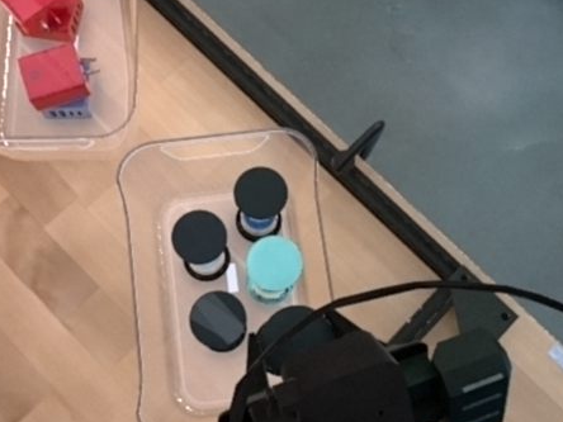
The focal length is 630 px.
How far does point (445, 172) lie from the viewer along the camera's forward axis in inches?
58.07

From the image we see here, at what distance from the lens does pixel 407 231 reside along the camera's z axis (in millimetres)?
619

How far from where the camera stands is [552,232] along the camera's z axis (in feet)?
4.76

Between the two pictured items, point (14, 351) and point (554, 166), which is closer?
point (14, 351)

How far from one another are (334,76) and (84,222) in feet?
3.32

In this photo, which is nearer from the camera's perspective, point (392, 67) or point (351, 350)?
point (351, 350)

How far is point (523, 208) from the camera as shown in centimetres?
146.3

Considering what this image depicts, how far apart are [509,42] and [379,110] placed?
0.38 metres

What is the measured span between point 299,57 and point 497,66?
48.3 centimetres

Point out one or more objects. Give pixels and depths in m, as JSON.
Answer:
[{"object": "red plug charger", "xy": [39, 3], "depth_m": 0.614}, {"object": "teal hourglass", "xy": [271, 274], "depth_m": 0.510}]

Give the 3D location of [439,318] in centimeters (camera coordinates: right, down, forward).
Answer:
(15.1, 10.3, 59.9)

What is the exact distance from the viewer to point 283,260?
513mm

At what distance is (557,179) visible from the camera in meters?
1.49

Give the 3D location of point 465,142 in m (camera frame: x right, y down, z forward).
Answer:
(0.435, -0.161, 1.497)

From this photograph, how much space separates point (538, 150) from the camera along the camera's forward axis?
1.50 metres

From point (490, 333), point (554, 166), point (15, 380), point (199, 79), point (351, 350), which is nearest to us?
point (351, 350)

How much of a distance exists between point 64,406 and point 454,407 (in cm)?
40.0

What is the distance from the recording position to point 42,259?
61.3 cm
